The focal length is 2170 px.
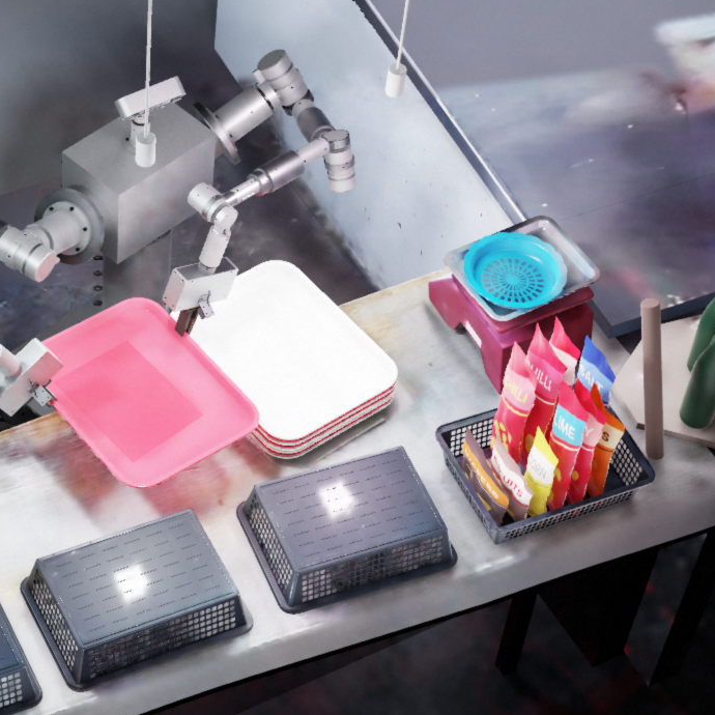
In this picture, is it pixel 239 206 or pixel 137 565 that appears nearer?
pixel 137 565

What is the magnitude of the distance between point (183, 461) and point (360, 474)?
14.32 inches

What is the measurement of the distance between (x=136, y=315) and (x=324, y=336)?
1.362ft

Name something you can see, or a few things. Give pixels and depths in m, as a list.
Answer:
- red packet (513, 397): 4.433 m
- pink plastic tray (122, 411): 4.468 m
- black plastic crate (149, 561): 4.254 m

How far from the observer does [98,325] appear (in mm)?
4611

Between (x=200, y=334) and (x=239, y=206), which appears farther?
(x=239, y=206)

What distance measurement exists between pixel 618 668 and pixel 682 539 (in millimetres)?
792

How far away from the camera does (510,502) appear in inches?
176.27

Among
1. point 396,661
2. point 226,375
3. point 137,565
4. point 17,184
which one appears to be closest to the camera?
point 137,565

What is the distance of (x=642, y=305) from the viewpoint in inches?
177.34

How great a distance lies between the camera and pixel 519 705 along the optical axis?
203.56 inches

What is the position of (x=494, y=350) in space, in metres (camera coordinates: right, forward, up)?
(0.299, 4.713, 0.015)

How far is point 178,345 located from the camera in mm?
4603

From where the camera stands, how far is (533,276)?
476.9 centimetres

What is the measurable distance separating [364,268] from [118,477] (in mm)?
1870

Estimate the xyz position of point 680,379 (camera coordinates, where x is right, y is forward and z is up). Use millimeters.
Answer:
(719, 4815, -50)

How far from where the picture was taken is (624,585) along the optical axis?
16.444 feet

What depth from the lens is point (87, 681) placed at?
4.150 m
